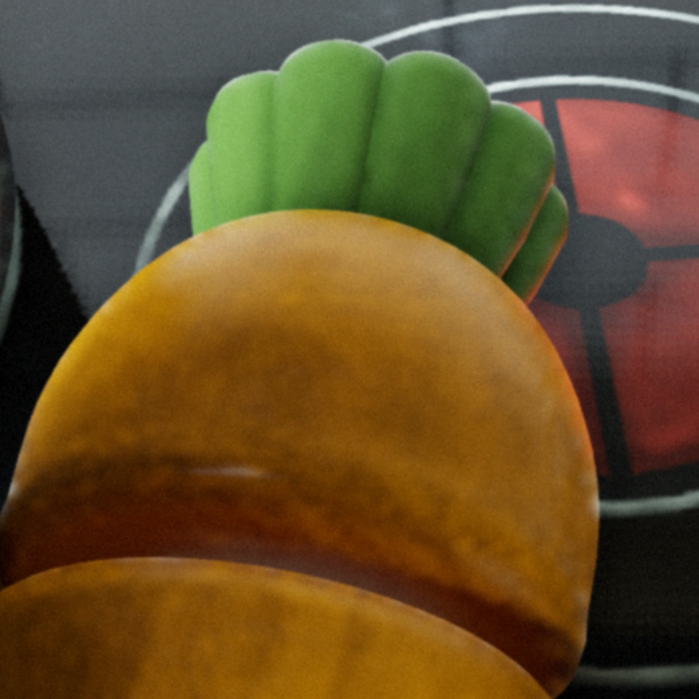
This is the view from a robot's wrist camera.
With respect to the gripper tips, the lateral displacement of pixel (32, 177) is 1.7 inches left.
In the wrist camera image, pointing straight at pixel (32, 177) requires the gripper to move up.
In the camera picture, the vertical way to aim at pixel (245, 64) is up.
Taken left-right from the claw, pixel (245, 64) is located 0.8 inches left.
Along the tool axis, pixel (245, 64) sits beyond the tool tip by 3.0 inches.
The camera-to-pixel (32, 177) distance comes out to 5.3 inches.
